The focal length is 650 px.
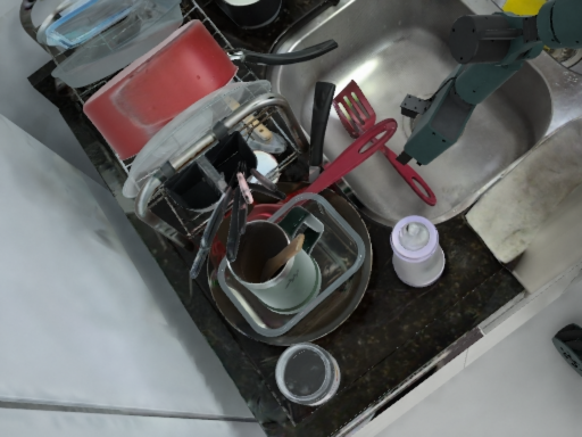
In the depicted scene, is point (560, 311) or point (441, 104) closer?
point (441, 104)

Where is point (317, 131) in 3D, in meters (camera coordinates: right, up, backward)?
(0.039, 0.128, -0.961)

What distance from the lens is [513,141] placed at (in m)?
1.172

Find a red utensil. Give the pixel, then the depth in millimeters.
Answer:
[356,157], 950 millimeters

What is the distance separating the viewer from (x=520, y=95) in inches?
44.43

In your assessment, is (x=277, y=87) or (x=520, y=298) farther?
(x=277, y=87)

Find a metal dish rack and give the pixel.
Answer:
[298, 137]

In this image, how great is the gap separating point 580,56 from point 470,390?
93.9 cm

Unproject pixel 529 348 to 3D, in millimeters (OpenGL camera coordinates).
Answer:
(632, -346, -1730)

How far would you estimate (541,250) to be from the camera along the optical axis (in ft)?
2.946

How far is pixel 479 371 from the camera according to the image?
174.0 centimetres

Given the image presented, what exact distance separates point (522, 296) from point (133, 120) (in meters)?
0.600

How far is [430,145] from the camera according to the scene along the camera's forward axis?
34.38 inches

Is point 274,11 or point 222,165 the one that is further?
point 274,11

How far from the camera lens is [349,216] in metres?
0.980

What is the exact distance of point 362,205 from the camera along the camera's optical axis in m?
1.025

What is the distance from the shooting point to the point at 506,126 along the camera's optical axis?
1.183 metres

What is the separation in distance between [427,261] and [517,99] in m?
0.459

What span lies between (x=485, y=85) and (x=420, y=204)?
389mm

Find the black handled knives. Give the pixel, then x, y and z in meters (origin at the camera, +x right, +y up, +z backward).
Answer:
[243,188], at (-0.054, 0.035, -0.752)
